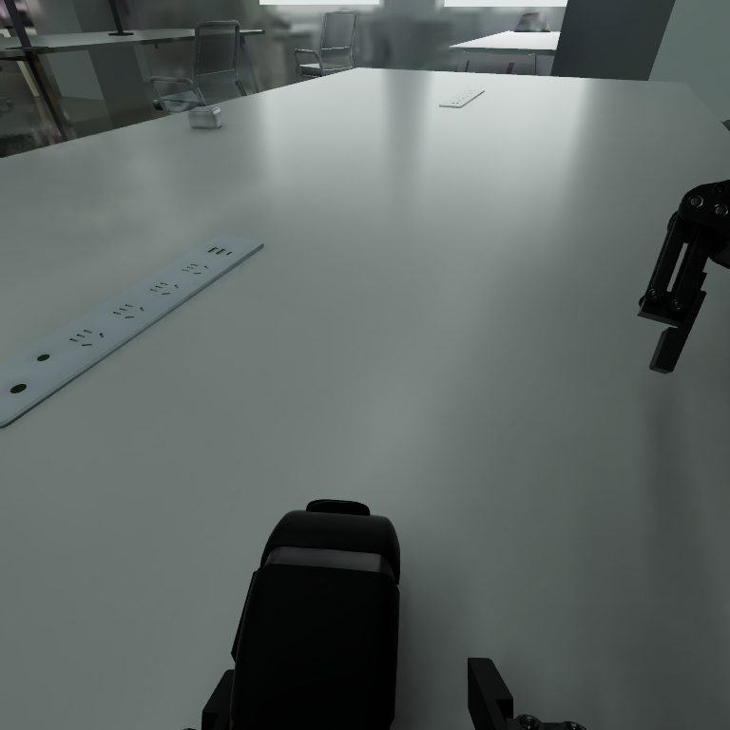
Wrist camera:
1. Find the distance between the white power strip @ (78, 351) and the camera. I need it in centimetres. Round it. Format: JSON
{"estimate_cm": 33}
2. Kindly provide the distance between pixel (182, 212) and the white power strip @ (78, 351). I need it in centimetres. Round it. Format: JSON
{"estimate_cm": 30}
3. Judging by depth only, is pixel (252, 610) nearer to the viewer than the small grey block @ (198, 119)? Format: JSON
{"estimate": true}
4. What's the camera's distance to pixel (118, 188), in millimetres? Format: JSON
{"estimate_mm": 640}
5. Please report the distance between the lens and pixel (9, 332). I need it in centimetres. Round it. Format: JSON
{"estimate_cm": 36}
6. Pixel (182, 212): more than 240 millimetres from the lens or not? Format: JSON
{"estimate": true}
